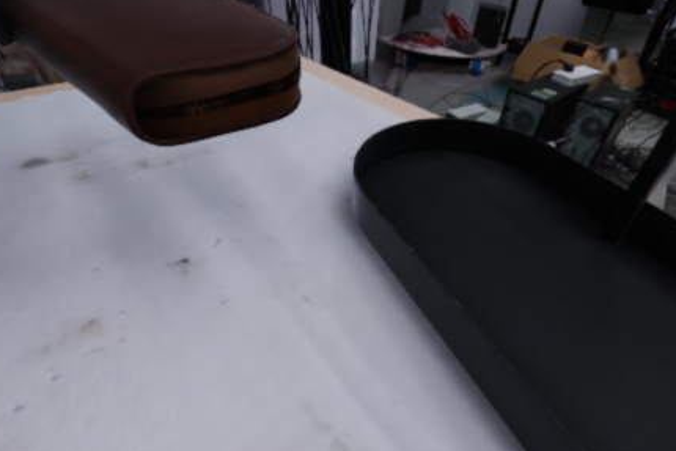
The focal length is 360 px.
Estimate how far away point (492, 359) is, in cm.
14.2
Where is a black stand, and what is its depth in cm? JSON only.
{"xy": [522, 266], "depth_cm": 21.2}
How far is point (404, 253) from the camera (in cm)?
18.4
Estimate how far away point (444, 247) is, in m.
0.22
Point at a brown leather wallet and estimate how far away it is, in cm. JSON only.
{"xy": [157, 80], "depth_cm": 11.5}
